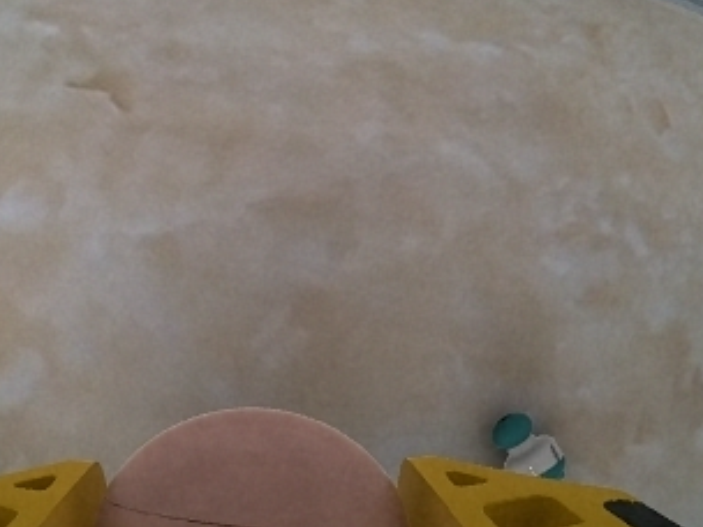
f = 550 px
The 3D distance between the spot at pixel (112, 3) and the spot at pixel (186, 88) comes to 6 centimeters.
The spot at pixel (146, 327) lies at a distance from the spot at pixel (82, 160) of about 6 centimeters.
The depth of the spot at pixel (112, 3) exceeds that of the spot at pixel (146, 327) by 3 centimeters.
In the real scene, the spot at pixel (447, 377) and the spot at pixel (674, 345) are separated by 9 centimeters, point to point.
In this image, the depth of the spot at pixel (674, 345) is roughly 18 centimeters.
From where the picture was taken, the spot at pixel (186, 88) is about 18 centimeters away.
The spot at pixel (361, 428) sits 15 centimeters from the camera.
